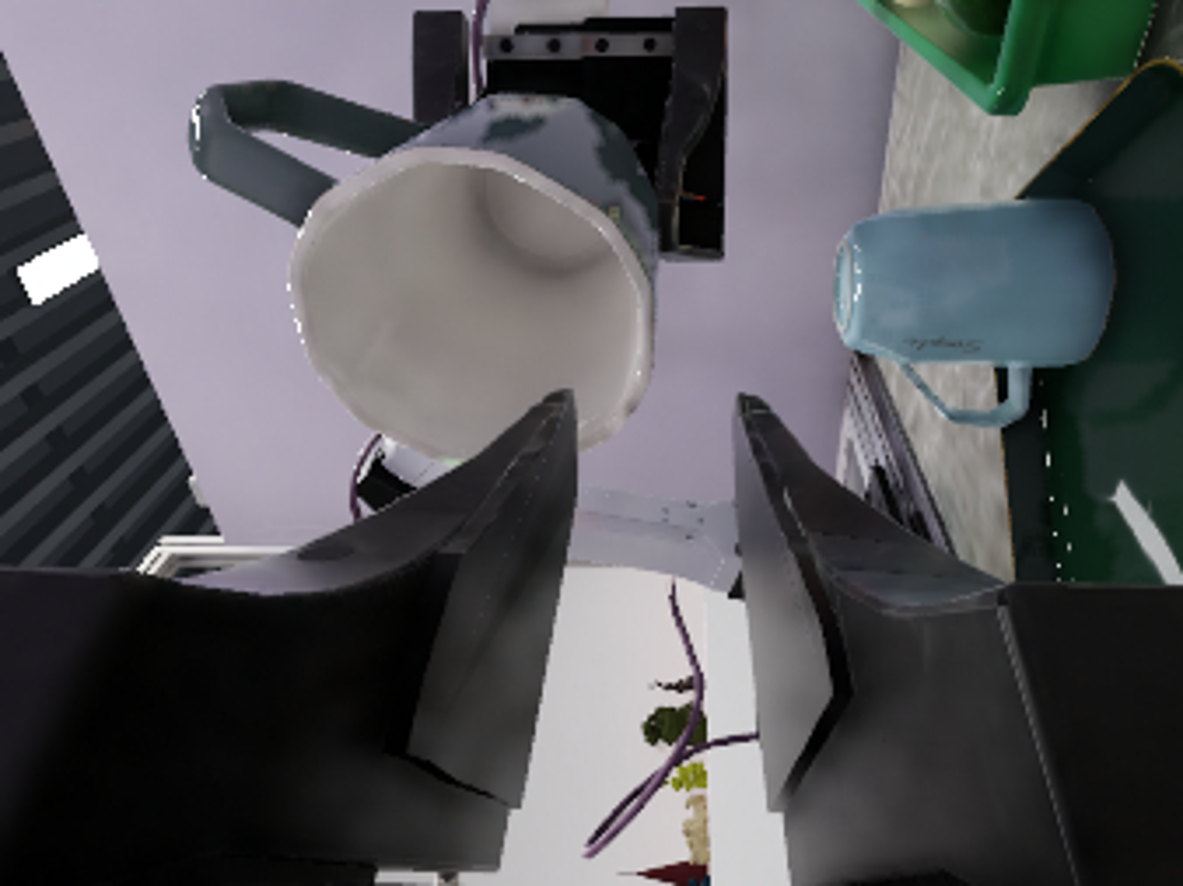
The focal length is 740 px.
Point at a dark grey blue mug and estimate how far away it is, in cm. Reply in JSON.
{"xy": [516, 292], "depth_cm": 26.1}
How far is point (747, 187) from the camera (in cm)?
77.9
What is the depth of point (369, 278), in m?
0.20
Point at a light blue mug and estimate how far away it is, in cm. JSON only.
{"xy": [1009, 253], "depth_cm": 33.2}
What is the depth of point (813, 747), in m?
0.08
